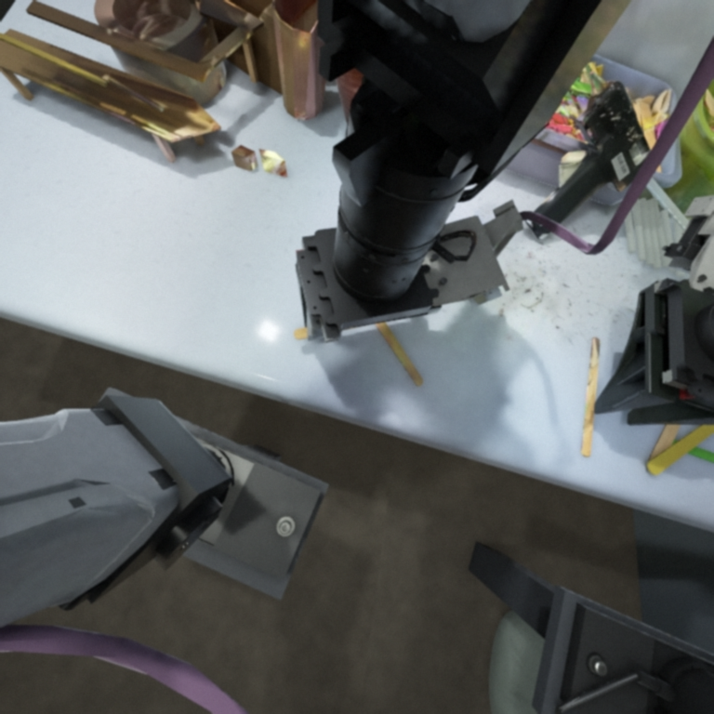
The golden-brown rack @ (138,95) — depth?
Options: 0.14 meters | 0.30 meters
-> 0.30 meters
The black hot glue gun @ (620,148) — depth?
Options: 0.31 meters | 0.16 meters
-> 0.31 meters
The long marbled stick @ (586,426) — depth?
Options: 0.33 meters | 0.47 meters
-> 0.33 meters
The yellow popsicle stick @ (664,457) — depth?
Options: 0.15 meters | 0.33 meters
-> 0.33 meters
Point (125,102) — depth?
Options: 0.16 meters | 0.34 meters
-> 0.34 meters
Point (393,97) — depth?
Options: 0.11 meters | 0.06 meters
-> 0.11 meters
